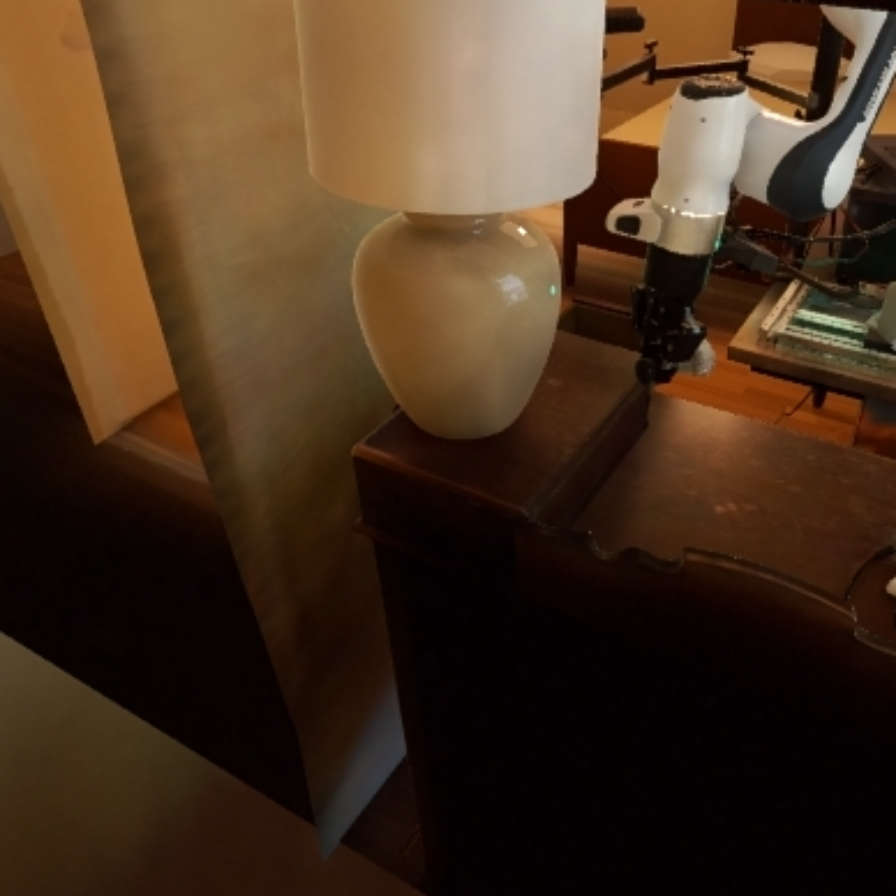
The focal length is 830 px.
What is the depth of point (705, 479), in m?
1.12
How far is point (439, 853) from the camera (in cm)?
143.5
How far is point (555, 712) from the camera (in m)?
1.05
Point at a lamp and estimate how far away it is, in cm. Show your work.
Pixel: (509, 121)
Edge pixels: (307, 144), (597, 116)
Size in the image = √((597 - 307)² + (144 - 116)²) = 291 px
Actual size ≈ 27.4 cm
Distance = focal length · actual size / size in the image = 830 · 27.4 / 291 = 78.2 cm
